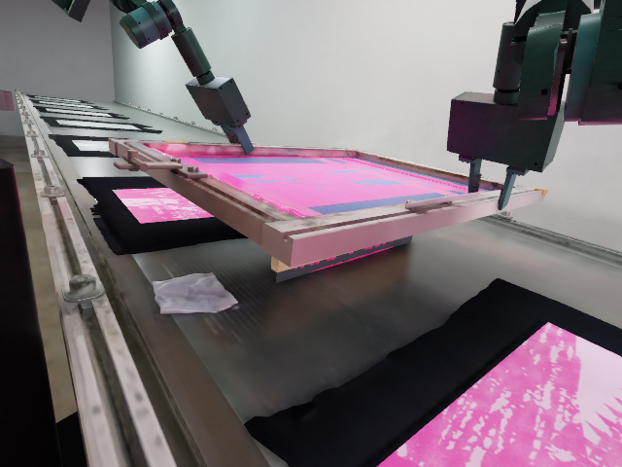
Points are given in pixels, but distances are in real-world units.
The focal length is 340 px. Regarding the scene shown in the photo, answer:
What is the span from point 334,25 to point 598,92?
2138 millimetres

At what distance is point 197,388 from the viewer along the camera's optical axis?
365mm

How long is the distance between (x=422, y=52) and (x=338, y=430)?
1.726 meters

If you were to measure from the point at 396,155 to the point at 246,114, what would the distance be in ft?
3.998

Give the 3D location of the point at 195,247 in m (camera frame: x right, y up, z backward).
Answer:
(-0.239, -0.029, -0.703)

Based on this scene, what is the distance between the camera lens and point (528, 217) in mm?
1347

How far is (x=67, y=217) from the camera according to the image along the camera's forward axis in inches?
26.92

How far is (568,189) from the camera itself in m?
1.237

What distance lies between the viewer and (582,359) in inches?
19.87

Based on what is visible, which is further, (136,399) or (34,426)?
(34,426)

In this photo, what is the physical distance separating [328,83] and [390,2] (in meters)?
0.541

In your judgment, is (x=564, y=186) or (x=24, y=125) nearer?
(x=564, y=186)

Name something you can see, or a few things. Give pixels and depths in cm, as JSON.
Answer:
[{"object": "grey metal rail", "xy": [604, 253], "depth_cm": 99.9}, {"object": "black shirt panel", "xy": [111, 225], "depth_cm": 74.9}, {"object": "white rag", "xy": [200, 289], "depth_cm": 54.4}]

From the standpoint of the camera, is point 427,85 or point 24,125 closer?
point 427,85

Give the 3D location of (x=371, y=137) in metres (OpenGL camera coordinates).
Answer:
(0.340, 0.536, -1.900)

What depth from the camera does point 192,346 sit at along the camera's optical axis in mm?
425

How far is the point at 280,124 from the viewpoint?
2.546m

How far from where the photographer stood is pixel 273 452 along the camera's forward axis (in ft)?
1.011
